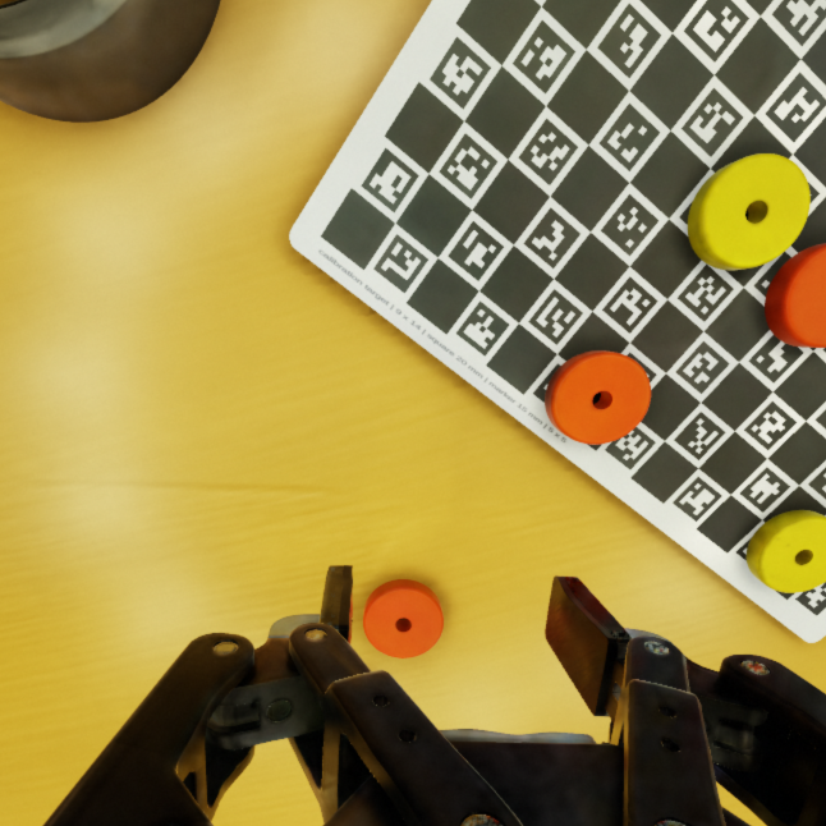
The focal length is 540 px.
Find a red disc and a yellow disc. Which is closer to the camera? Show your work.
Red disc: pixel (414, 628), depth ~ 24.5 cm
Yellow disc: pixel (784, 192), depth ~ 18.5 cm
Depths: 18.5 < 24.5
Answer: yellow disc
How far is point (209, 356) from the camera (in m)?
0.221
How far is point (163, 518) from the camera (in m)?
0.239
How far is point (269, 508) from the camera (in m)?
0.239
